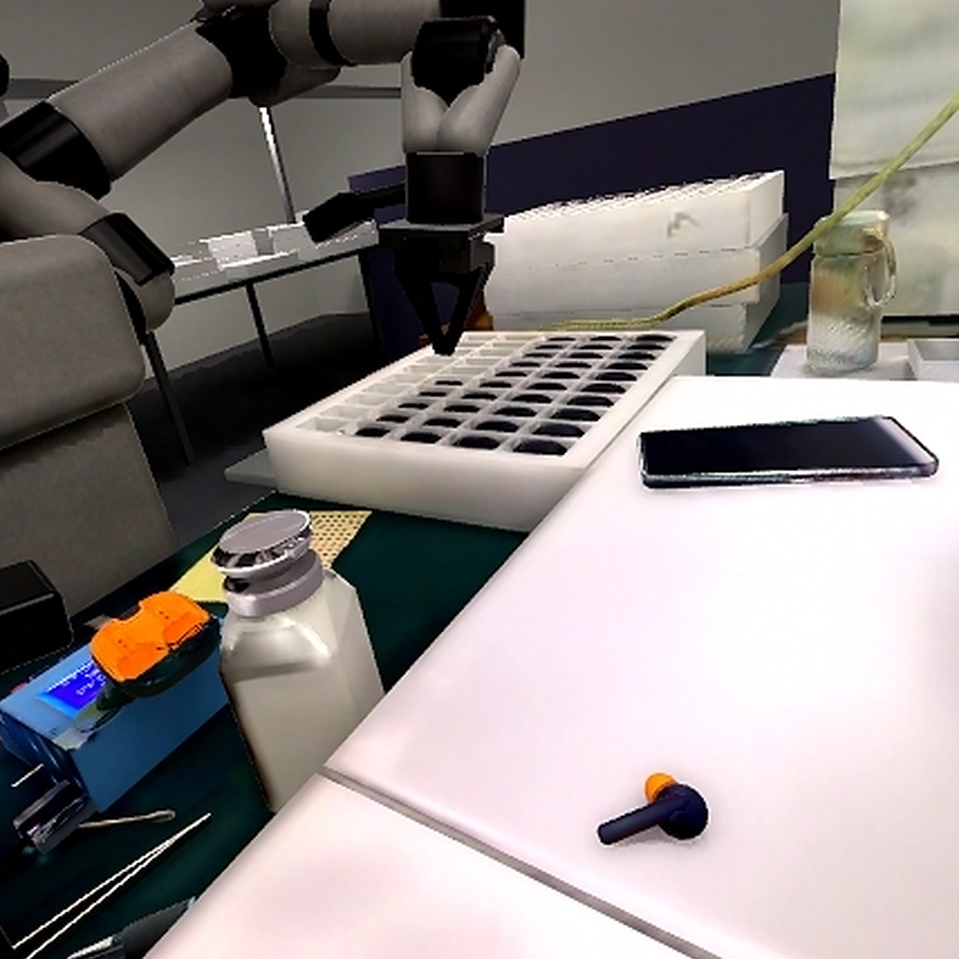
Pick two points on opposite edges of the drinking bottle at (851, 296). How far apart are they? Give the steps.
Physical size ≈ 15.2 cm
Opposite edges: (848, 371), (856, 211)
Size in pixels = √((856 − 848)² + (371 − 211)²) = 160 px
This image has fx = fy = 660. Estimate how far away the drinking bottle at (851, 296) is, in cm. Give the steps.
Depth = focal length × physical size / size in pixels = 660 × 15.2 / 160 = 62.7 cm
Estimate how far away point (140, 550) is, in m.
0.584
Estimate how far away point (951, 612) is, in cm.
27.9
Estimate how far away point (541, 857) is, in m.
0.211
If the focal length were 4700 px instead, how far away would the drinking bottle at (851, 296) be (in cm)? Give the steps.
Depth = focal length × physical size / size in pixels = 4700 × 15.2 / 160 = 446.5 cm
